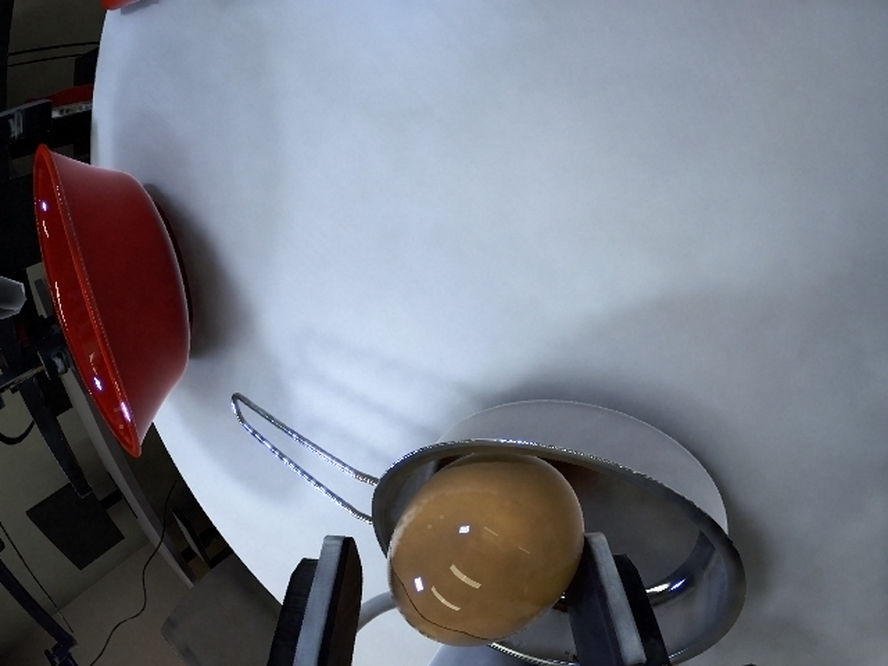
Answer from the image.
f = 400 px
Does reaching the red bowl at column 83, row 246 mean moving the hand left or right? Answer in a sentence.
Relative to my fingers, the red bowl is on my left.
What's the approach-axis offset to the red bowl from the fingertips? Answer in a sentence.
Moving straight along its axis, the tool tip reaches the level of the red bowl after 3.9 centimeters.
what is distance of the spot at column 522, row 243 to the camera
Answer in a sentence.
The estimated depth of the spot at column 522, row 243 from the camera is 8.2 centimeters.
Measured only along the gripper's pointing direction, how far away from the fingertips is the spot at column 294, row 67? Answer in a sentence.
The approach-axis offset between the TCP and the spot at column 294, row 67 is 5.3 centimeters.
